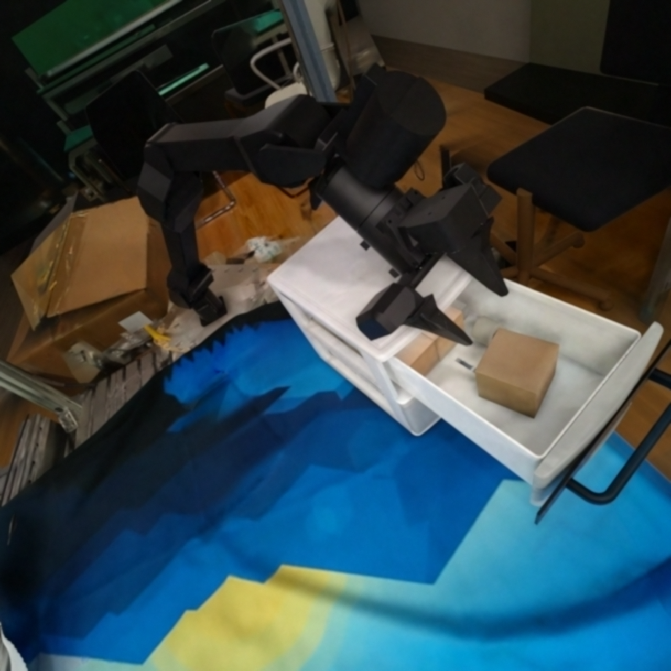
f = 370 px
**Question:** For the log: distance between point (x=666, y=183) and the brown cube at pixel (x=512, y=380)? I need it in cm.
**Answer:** 108.0

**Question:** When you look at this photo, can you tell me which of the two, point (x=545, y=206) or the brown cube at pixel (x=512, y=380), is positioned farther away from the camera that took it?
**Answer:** point (x=545, y=206)

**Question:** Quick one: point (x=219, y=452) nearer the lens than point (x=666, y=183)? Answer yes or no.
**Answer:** yes

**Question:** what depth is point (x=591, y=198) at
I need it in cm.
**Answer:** 102.6

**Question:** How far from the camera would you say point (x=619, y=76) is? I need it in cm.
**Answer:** 115.8

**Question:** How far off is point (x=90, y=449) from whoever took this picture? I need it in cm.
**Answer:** 71.1

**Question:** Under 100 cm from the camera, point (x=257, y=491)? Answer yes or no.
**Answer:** yes

